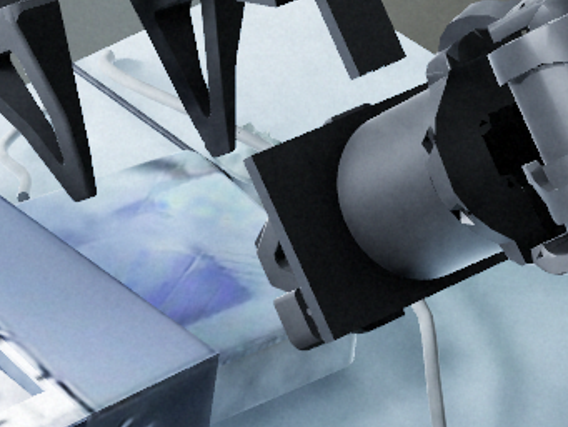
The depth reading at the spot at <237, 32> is 117.9 centimetres.
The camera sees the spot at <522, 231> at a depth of 99.5 centimetres.
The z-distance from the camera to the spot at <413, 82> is 138.0 centimetres.
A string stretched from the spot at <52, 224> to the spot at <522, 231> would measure 27.8 centimetres.
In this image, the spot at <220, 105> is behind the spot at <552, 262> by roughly 19.9 centimetres.
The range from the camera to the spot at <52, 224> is 122.1 centimetres.
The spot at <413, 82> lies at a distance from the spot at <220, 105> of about 21.2 centimetres.
